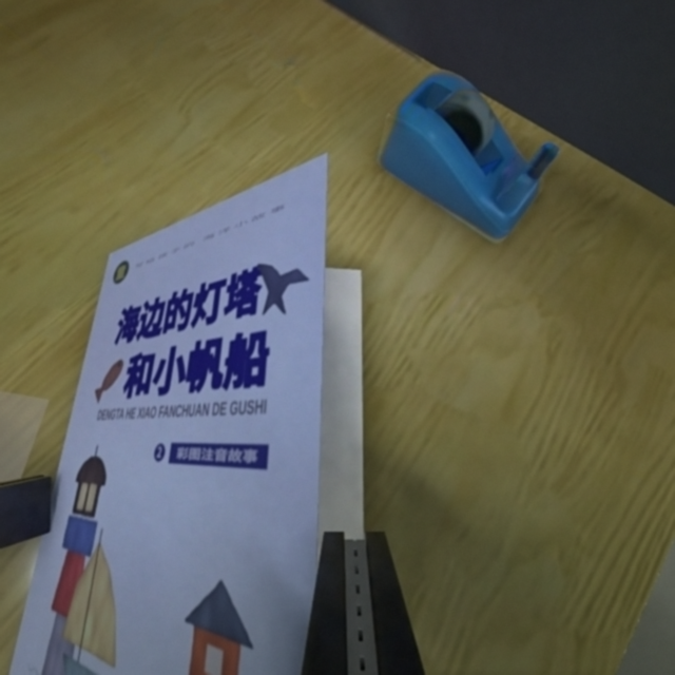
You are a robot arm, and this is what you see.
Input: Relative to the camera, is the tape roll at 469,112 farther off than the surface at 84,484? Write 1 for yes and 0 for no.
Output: 1
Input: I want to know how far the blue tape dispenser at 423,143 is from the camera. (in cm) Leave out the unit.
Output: 20.2
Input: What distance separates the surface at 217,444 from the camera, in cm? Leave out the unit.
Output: 11.2
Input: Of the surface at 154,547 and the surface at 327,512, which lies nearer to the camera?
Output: surface at 154,547
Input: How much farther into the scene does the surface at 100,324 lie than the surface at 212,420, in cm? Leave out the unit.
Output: 5.9
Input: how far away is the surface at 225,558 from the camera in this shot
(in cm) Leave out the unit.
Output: 9.9
